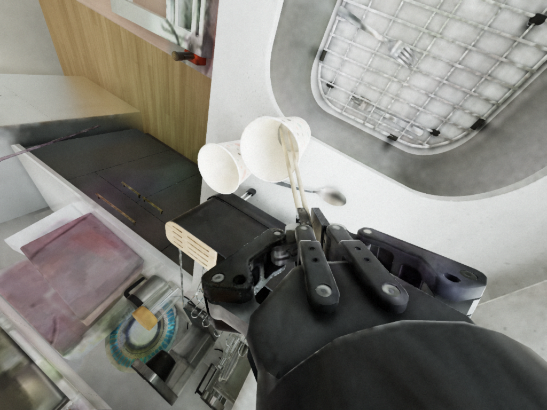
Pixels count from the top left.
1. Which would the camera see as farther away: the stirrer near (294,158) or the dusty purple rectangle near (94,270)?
the dusty purple rectangle
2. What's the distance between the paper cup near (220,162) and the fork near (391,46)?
0.414 meters
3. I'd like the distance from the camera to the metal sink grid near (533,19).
0.294 meters
